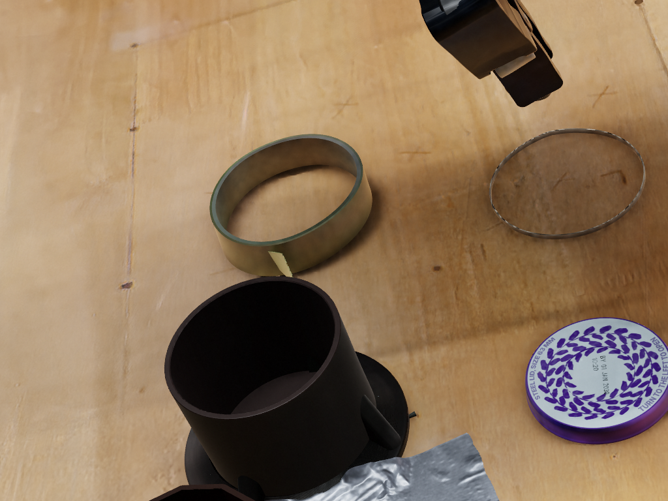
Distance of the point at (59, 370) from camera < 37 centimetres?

No

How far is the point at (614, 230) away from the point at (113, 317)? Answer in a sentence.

From the point at (614, 230) to the point at (113, 317) it is 26.0 centimetres.

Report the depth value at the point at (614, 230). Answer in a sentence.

The camera's distance to the point at (614, 230) comes out to 73.1 centimetres.

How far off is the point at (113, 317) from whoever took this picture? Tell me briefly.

The point at (113, 317) sits 78.3 centimetres from the camera.

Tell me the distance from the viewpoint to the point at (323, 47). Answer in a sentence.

The estimated depth of the point at (323, 47) from the camera is 90.4 centimetres.

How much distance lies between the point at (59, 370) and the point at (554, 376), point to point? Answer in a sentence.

The Euclidean distance from the point at (59, 370) to the point at (554, 376) measures 25.7 centimetres.

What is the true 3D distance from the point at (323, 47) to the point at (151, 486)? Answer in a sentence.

The straight-line distance between the point at (323, 47) and the point at (151, 486) is 32.2 centimetres.

